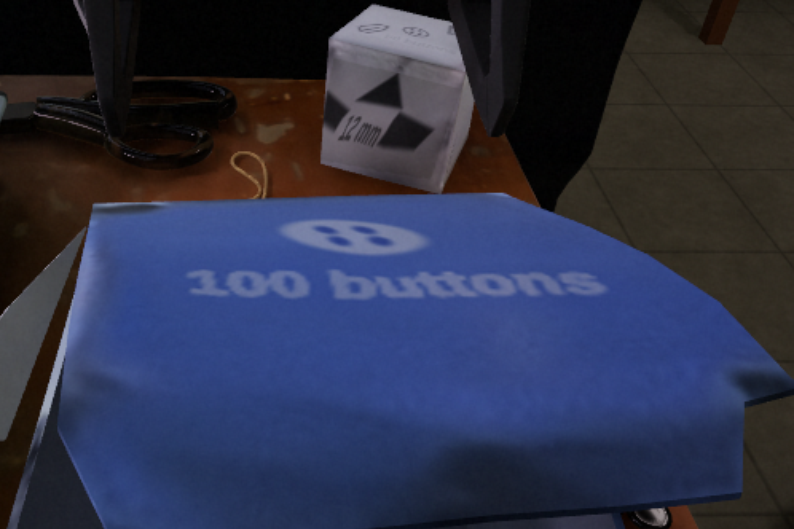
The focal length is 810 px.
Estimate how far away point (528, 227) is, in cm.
11.6
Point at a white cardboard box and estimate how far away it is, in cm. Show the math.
Pixel: (385, 104)
Endpoints: (377, 178), (415, 14)
Span in pixels = sqrt((415 - 377)^2 + (178 - 14)^2) = 168 px
Physical span ≈ 9.3 cm
Distance = focal length * physical span / span in pixels = 810 * 9.3 / 168 = 44.8 cm
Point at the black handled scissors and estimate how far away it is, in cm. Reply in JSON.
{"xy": [153, 121], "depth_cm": 47.7}
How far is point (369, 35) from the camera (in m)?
0.424
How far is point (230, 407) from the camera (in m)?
0.076
